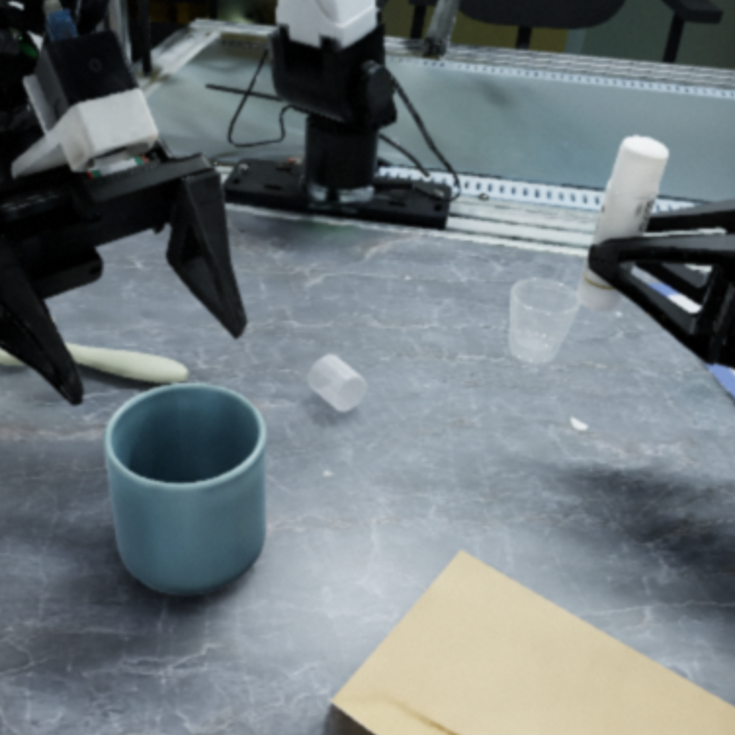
In this image, the depth of the small clear cup seen at (540,331) is roughly 547 mm.
The teal cup seen at (182,499) lies at a distance from the white glue stick seen at (620,217) of about 262 mm.
In this image, the depth of the peeler seen at (165,368) is roughly 513 mm.
Measured from the camera, the white glue stick seen at (620,217) is 434 mm away.
The real-world distance between the small clear cup seen at (540,331) and the peeler seen at (165,368) is approximately 244 mm.
A string stretched from the surface at (284,284) to the surface at (260,86) would measure 443 mm.
Of the two, the surface at (274,728) and the surface at (86,403), the farther is the surface at (86,403).
